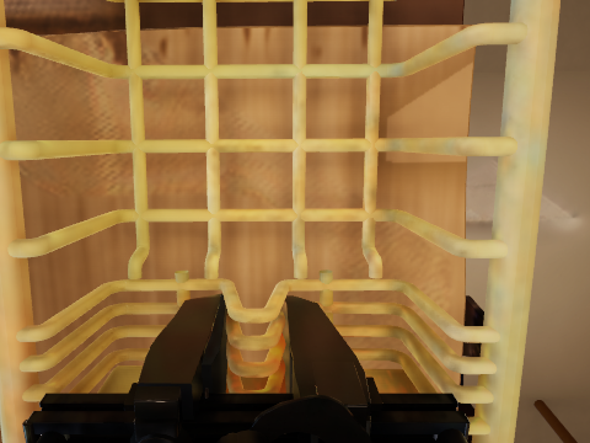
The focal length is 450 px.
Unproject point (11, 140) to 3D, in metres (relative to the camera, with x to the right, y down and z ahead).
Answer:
(-0.067, -0.019, 0.103)

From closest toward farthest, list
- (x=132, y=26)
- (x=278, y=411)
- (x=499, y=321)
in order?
1. (x=278, y=411)
2. (x=499, y=321)
3. (x=132, y=26)

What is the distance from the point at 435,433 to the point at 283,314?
0.179 ft

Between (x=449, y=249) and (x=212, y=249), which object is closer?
(x=449, y=249)

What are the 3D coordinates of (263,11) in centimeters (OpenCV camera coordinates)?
(-1.2, -8.0, 17.3)

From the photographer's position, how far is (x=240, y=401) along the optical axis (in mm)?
107

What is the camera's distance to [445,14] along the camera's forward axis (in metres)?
0.18

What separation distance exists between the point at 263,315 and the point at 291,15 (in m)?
0.12

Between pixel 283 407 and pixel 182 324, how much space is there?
0.04 m

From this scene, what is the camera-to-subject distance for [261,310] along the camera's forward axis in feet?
0.41

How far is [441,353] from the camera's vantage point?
12.0 cm

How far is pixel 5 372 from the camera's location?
10.7 centimetres

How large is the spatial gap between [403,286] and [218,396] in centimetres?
7.0

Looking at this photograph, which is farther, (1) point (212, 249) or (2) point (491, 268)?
(1) point (212, 249)

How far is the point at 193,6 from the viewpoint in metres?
0.17

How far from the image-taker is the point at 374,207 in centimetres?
15.9

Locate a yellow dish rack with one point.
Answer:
[513, 265]

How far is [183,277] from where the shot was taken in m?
0.15
